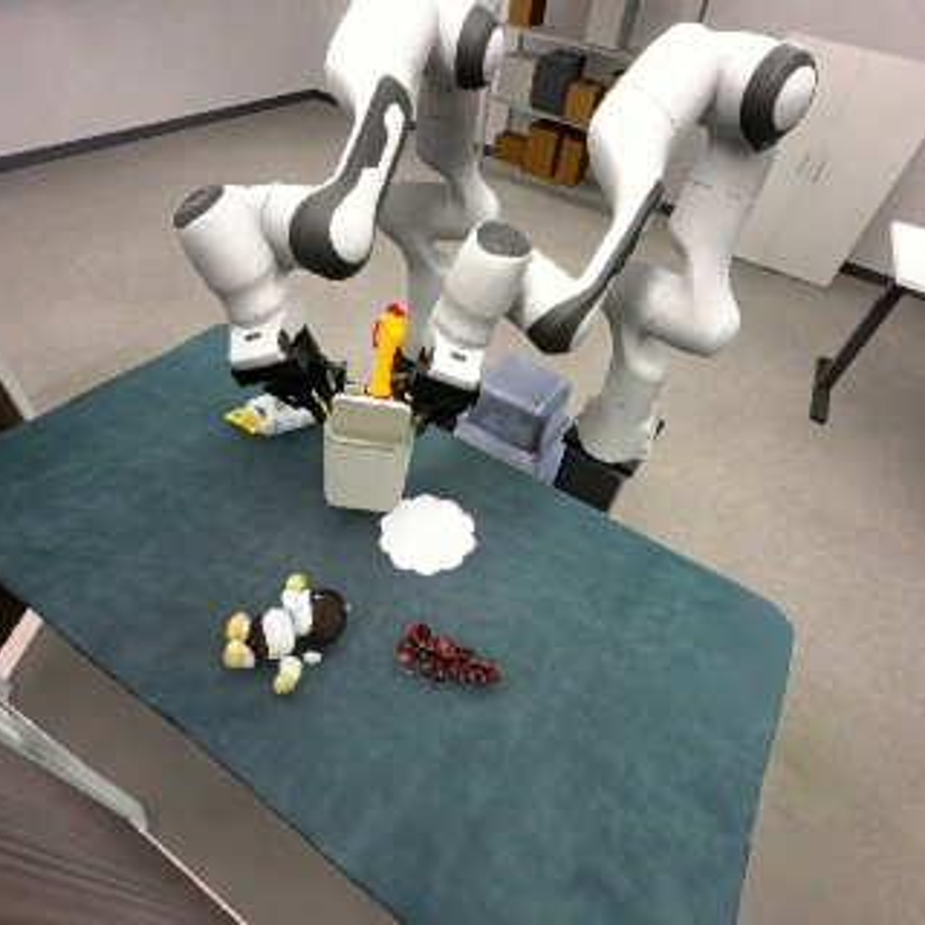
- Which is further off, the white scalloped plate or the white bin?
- the white scalloped plate
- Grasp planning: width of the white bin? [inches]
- 5.2 in
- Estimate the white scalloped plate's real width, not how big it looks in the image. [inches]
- 6.0 in
